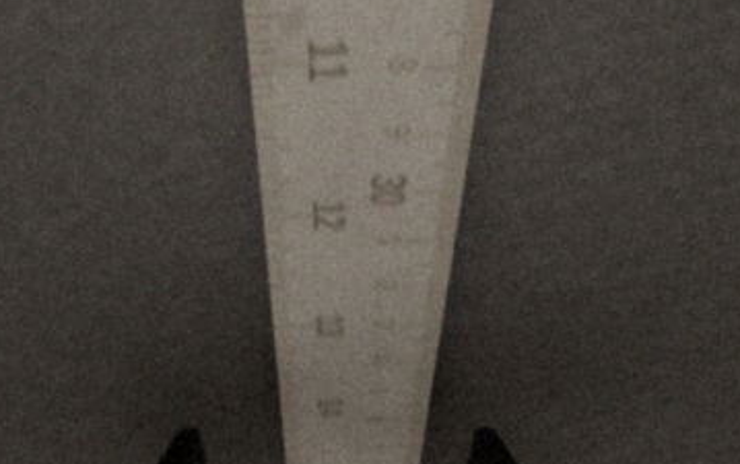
The spot at pixel (x=289, y=277) sits 0.11 meters from the camera.
From the camera's viewpoint, the closer of the spot at pixel (x=421, y=330) and the spot at pixel (x=427, y=186) is the spot at pixel (x=427, y=186).
Between the spot at pixel (x=289, y=419) and the spot at pixel (x=423, y=236), the one closer to the camera is the spot at pixel (x=423, y=236).
As far as I can tell, the spot at pixel (x=433, y=349) is 0.12 meters from the camera.
The real-world distance between the spot at pixel (x=289, y=419) and the spot at pixel (x=421, y=330) is approximately 0.04 meters.
